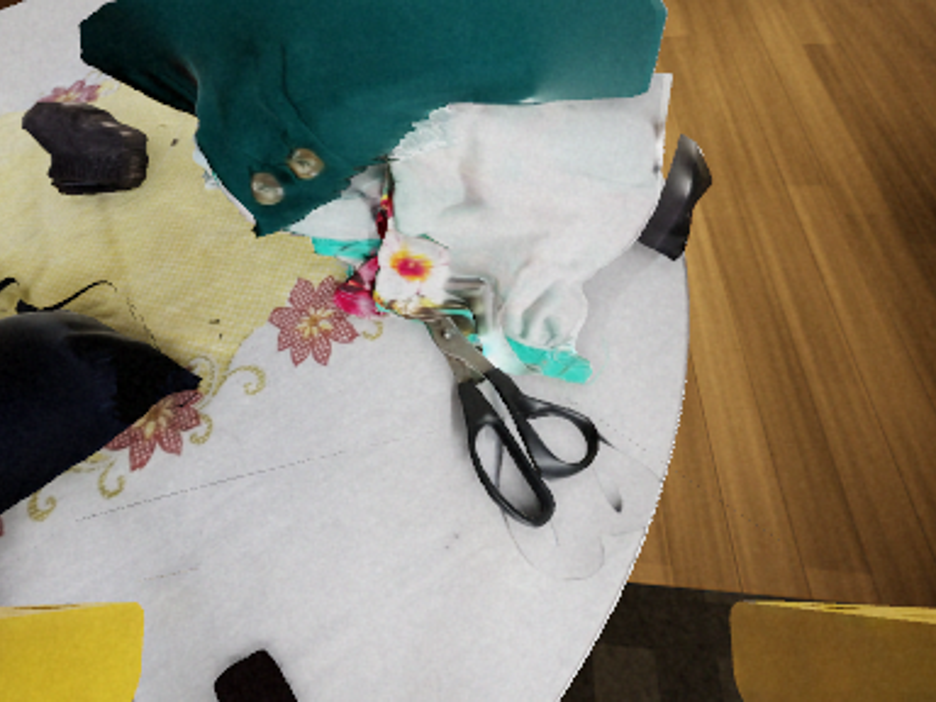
Q: The black handled scissors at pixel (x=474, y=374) — how much sideways and how much up or down to line up in inches?
A: Right 1.2 inches; up 2.0 inches
Q: The black curved scrap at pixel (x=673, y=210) — how much sideways and how much up or down to line up in inches?
A: Right 6.4 inches; up 6.1 inches
Q: The spot at pixel (x=337, y=695) — how much sideways and how much up or down to line up in inches?
A: Left 1.6 inches; down 4.0 inches
Q: The spot at pixel (x=561, y=352) — how much sideways and how much up or down to line up in inches?
A: Right 3.1 inches; up 2.4 inches
Q: my fingertips and the spot at pixel (x=571, y=605): how far apart in inches?
A: 6.8 inches
Q: How far should the end effector advance along its axis to be level with the black curved scrap in inches?
A: 7.5 inches
